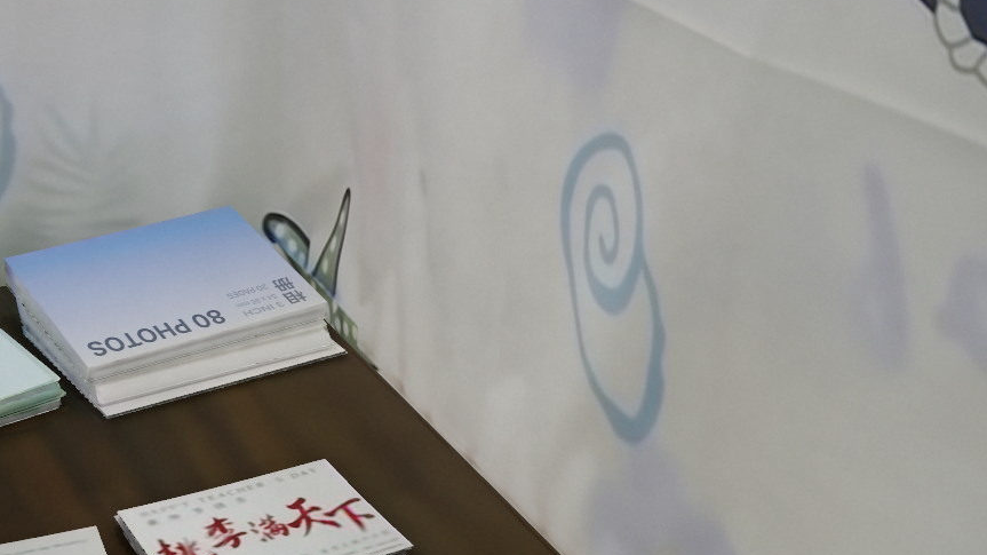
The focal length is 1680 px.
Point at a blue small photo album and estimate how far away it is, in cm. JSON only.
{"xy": [253, 290], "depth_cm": 99.4}
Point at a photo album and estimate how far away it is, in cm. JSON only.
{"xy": [285, 343], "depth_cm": 97.4}
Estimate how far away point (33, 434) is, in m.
0.891
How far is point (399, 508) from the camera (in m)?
0.832
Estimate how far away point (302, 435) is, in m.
0.896
